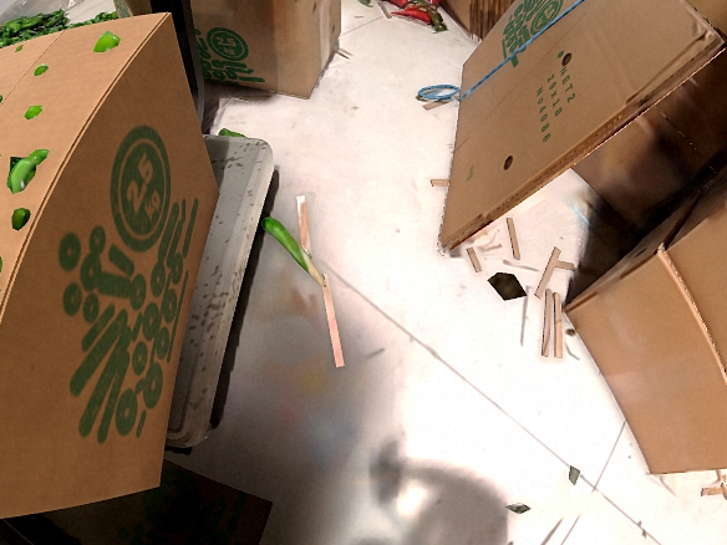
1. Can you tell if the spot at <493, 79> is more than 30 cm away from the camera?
yes
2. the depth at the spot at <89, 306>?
about 15.3 cm
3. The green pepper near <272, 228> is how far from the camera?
about 44.8 cm
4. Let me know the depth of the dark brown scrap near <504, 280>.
about 48.1 cm
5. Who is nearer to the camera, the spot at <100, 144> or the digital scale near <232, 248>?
the spot at <100, 144>
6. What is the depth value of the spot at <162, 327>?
about 25.2 cm
